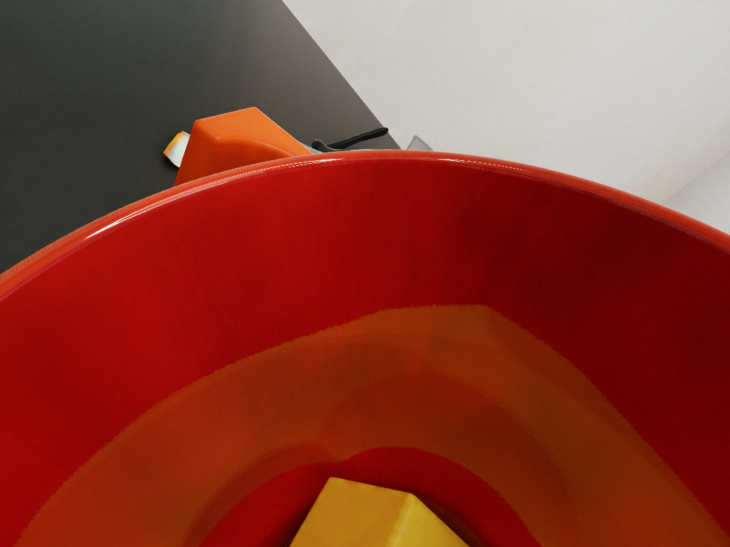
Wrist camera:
I want to know how far the spot at pixel (x=507, y=147) is from the spot at pixel (x=534, y=510). I need it in meters.
Answer: 1.292m.
What's the z-distance of the spot at pixel (x=508, y=338) from the camera (meters)?
Answer: 0.076m.
distance from camera to the spot at pixel (x=534, y=510) (meters)?
Answer: 0.090m.
Now determine: the spot at pixel (x=25, y=129) or the spot at pixel (x=563, y=483), which is farther from the camera?
Answer: The spot at pixel (x=25, y=129).
How far are the spot at pixel (x=411, y=376) and the spot at pixel (x=25, y=129) from each other (meters)?
Answer: 0.191m.
Along the viewing direction, how far away is the spot at pixel (x=507, y=147) (meters)?
Answer: 1.246m.
Estimate the camera's range to the spot at pixel (x=224, y=433). I need it in meters.
Answer: 0.080m.
I need the actual distance from the spot at pixel (x=224, y=433) to the spot at pixel (x=508, y=338), not the on-screen one. I need it in meters.
Answer: 0.054m.
